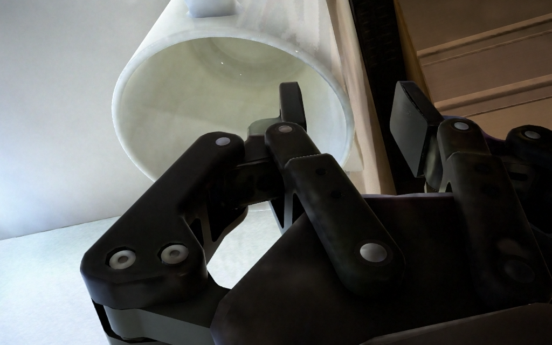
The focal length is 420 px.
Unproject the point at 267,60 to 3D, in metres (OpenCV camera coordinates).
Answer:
(-0.005, -0.065, 0.243)

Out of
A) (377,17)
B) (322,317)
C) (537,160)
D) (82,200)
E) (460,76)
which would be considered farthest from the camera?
(377,17)

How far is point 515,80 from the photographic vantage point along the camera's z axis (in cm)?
59.4

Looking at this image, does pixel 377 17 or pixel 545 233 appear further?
pixel 377 17

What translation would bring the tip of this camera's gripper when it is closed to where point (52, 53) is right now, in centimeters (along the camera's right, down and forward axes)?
(-16.4, -4.4, 8.5)

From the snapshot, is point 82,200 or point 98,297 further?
point 82,200

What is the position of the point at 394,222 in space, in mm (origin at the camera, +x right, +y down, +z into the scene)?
(26, 11, 93)

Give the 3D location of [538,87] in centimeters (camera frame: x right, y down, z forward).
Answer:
(36.6, -11.8, 58.6)

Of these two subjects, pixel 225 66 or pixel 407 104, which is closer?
pixel 407 104

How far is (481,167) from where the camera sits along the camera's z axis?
0.325 ft

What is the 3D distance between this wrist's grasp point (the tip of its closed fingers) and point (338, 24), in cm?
36.5

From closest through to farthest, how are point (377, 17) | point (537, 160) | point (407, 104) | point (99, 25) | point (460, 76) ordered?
point (537, 160)
point (407, 104)
point (99, 25)
point (460, 76)
point (377, 17)

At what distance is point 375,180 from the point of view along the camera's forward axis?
22.45 inches

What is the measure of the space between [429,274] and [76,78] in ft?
0.847

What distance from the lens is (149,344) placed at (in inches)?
3.48

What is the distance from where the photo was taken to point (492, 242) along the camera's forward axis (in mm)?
78

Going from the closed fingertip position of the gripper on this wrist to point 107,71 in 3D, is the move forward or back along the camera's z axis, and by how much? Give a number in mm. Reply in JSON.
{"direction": "forward", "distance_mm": 93}

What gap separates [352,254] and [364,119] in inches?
21.01

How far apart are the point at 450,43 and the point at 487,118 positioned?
20.0 cm

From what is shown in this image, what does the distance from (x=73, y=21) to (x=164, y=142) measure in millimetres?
107

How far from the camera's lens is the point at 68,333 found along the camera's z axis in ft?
1.015

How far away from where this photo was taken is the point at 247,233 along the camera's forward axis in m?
0.311

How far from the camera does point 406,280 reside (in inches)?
3.14

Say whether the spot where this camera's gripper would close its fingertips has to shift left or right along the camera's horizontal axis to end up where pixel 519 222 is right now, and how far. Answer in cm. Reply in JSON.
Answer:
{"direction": "right", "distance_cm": 2.0}

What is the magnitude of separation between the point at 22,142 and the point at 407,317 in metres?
0.325

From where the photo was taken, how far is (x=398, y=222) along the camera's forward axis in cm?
9.3

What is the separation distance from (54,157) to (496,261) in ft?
1.079
